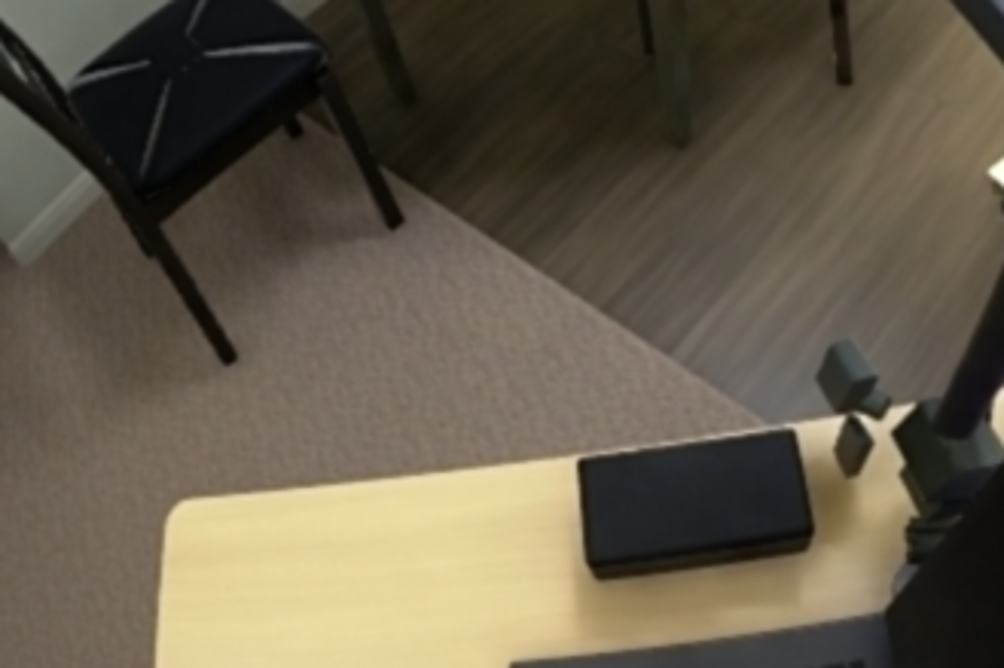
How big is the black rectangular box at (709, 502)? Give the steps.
Physical span ≈ 14.5 cm
Edge pixels: (580, 521), (808, 488)
Span in the image = √((808 − 580)² + (521 − 488)²) = 230 px
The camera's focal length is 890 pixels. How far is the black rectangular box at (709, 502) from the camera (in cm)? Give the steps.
Distance = focal length × physical span ÷ span in the image = 890 × 14.5 ÷ 230 = 56.1 cm
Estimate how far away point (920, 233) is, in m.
1.544
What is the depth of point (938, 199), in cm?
157.6
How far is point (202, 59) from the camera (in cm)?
132.0
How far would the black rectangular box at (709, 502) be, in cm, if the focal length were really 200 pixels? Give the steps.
Distance = focal length × physical span ÷ span in the image = 200 × 14.5 ÷ 230 = 12.6 cm
